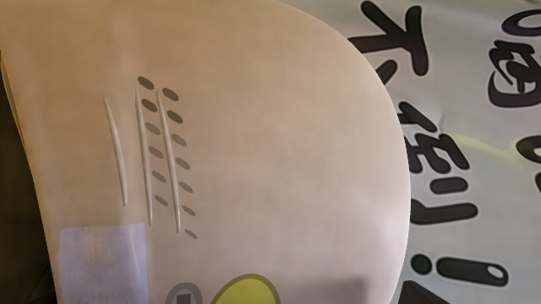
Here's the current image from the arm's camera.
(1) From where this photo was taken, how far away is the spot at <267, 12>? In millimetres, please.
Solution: Approximately 115 millimetres.
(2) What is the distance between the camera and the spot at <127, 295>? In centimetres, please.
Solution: Approximately 7.3 centimetres.
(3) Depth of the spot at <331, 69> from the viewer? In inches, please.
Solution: Approximately 4.3 inches.
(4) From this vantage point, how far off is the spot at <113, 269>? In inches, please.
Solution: Approximately 2.8 inches.
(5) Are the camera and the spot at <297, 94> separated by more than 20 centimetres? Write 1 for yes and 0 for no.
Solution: 0
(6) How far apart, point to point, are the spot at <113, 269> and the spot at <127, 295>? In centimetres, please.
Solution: Approximately 0.7 centimetres.
